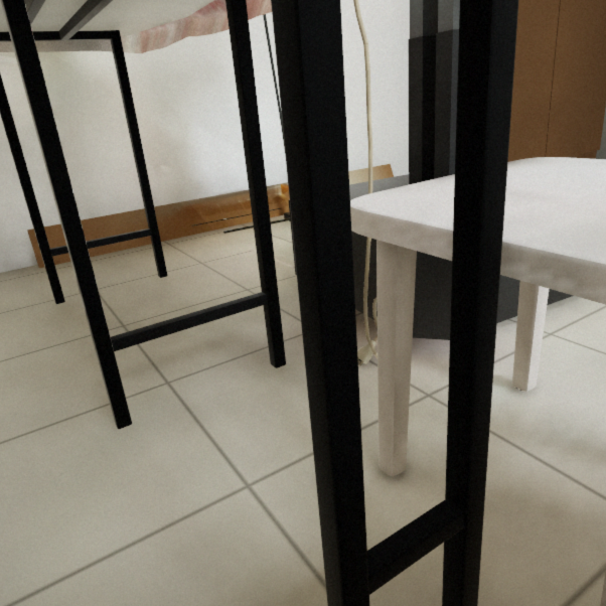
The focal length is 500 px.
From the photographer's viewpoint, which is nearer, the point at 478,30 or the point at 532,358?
the point at 478,30

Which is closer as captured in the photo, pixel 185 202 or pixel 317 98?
pixel 317 98

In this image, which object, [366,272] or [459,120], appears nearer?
[459,120]

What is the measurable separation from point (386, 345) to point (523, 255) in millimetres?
266

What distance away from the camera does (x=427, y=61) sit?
43.89 inches

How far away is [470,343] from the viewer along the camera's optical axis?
1.188 feet

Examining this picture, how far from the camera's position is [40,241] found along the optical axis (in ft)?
4.50

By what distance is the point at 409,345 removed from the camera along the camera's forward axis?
0.61m

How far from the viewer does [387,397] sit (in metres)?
0.64

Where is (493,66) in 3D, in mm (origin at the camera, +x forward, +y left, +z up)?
(290, -113, 139)

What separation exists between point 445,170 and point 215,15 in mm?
706

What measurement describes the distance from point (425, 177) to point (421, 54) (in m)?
0.27

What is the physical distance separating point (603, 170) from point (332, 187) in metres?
0.51

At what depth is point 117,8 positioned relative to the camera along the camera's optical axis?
3.457 feet

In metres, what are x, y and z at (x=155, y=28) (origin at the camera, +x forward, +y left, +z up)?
(1.428, 0.427, 0.795)

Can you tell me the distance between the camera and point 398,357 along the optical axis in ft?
1.99

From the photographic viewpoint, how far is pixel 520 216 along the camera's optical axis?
43.7 centimetres
